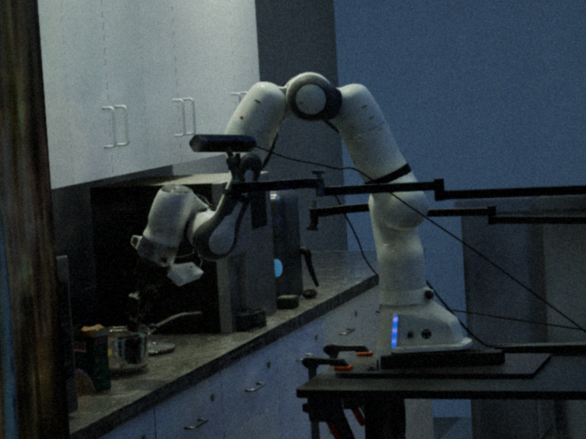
Tell me the distance between the camera and the surface at [112, 196]. Report lengths in meters. No need to be exact. Just the number.

5.2

Tell me the distance between the camera and the surface at [322, 344]. Report lengths in meters. No need to be exact. Just the number.

5.8

Tell me the distance between the camera and the cupboard door at [120, 23]. Report lengths in meters. No need to be exact. Just the number.

5.0

Tell me the distance between the camera and the surface at [88, 48]. Report lengths in meters. No need to be exact. Just the number.

4.8

